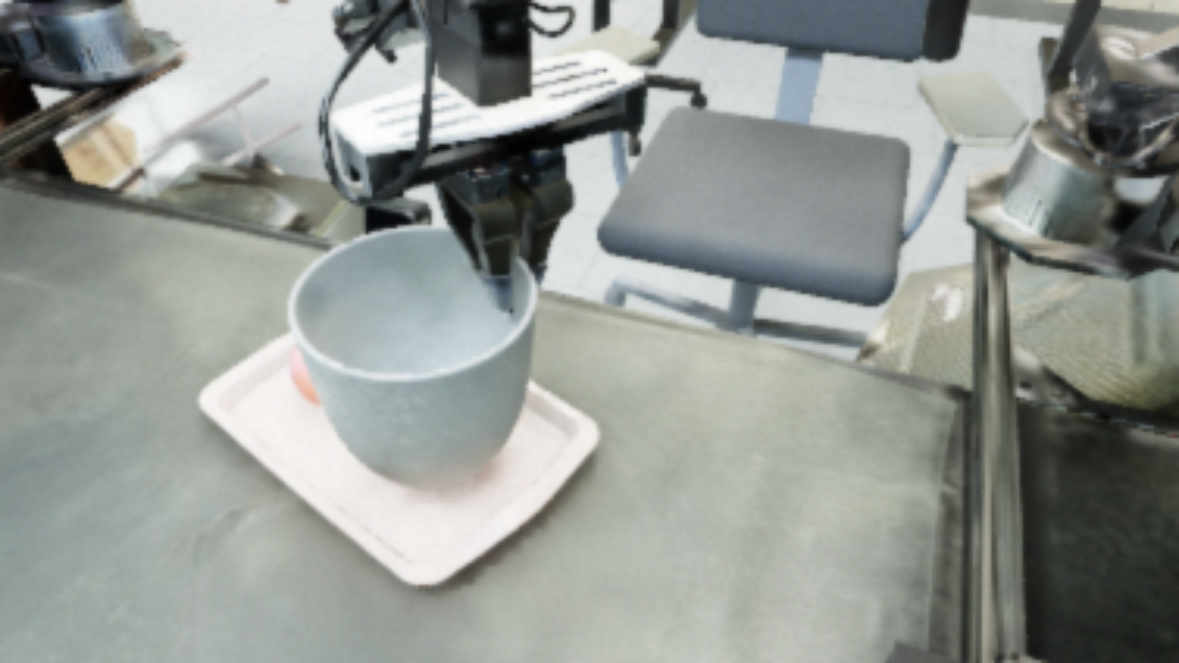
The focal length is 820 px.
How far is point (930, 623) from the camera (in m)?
0.407
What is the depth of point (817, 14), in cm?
144.6
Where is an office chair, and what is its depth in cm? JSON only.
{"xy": [683, 207], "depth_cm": 130.0}
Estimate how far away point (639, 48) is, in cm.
121.1
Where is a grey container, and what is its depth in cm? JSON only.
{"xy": [436, 408], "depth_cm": 38.5}
